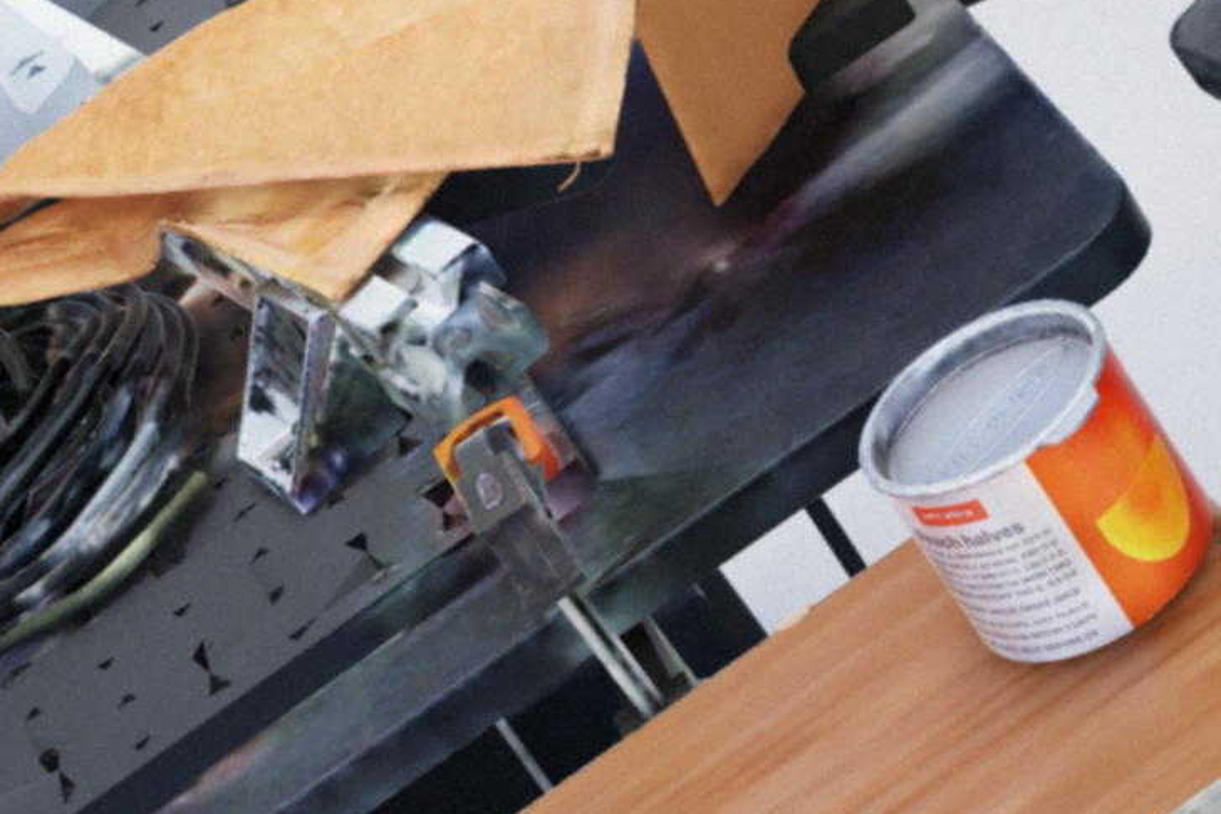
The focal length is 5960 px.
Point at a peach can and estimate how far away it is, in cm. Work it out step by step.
Pixel: (1089, 581)
Edges: (954, 598), (1175, 448)
Size in pixels = sqrt((1175 - 954)**2 + (598 - 448)**2) = 267 px
Physical size ~ 6.2 cm
Depth = focal length * physical size / size in pixels = 5960 * 6.2 / 267 = 138.4 cm
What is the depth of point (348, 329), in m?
1.62
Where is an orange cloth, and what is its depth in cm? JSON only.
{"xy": [307, 135], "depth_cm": 164.9}
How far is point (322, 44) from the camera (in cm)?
166.1
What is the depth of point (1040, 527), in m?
1.37
